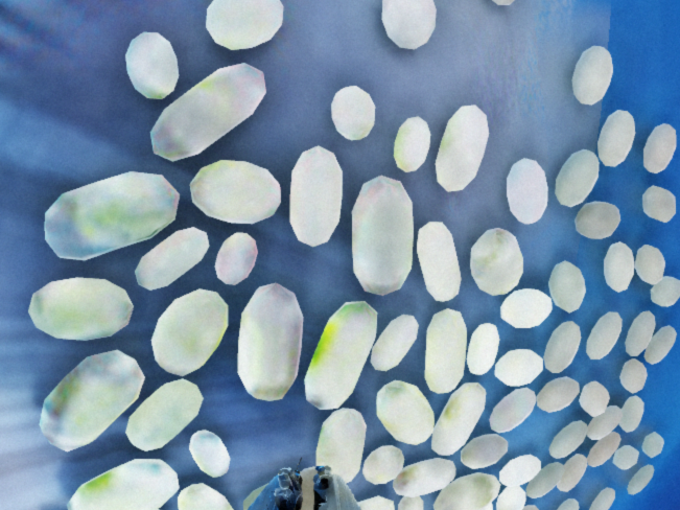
How far is the shelled bean at (379, 221) beyond where the jaws currently end, along the gripper axis, in inches? Tell me briefly.
Answer:
0.4 inches more.
how far left-right is the shelled bean at (379, 221) relative to the hand
(Unit: inches) Tell me briefly.
Answer:
Should be 0.5 inches to the right.
Please tell me how far I should go up or down in the gripper frame to center on the shelled bean at (379, 221). (Unit: inches) Tell me briefly.
Answer:
Looks like 1.9 inches up.
